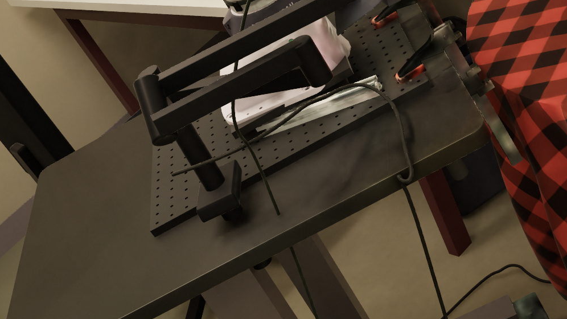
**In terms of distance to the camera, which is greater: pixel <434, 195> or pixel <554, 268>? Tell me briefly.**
Comparing pixel <554, 268> and pixel <434, 195>, the more distant object is pixel <434, 195>.

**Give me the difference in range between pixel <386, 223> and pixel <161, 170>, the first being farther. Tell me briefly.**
Along the optical axis, pixel <386, 223> is offset behind pixel <161, 170> by 1.15 metres.

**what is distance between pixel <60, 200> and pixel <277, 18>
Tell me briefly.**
Measured in 3D, the distance from pixel <60, 200> to pixel <277, 18> is 0.80 metres.

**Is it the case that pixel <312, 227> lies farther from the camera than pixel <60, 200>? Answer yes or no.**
No

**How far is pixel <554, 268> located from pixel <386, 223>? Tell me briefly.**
Pixel <554, 268> and pixel <386, 223> are 0.93 metres apart.

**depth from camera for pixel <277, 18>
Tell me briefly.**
Seen from the camera, pixel <277, 18> lies at a depth of 1.17 metres.

